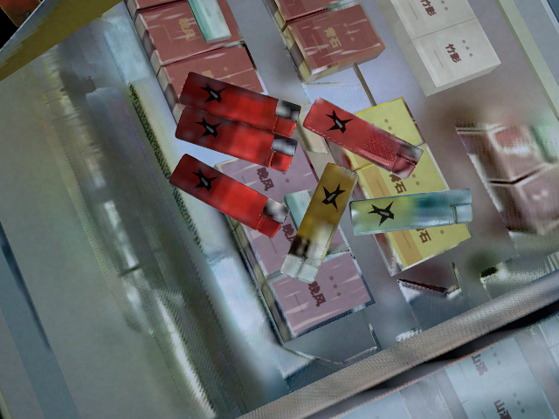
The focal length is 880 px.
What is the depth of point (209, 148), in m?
0.590
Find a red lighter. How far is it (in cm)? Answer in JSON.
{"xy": [234, 195], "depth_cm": 57.9}
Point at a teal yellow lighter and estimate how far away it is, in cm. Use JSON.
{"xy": [432, 204], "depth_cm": 57.7}
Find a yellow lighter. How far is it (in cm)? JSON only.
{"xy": [334, 185], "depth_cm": 57.9}
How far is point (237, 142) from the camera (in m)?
0.585
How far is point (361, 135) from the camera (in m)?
0.585
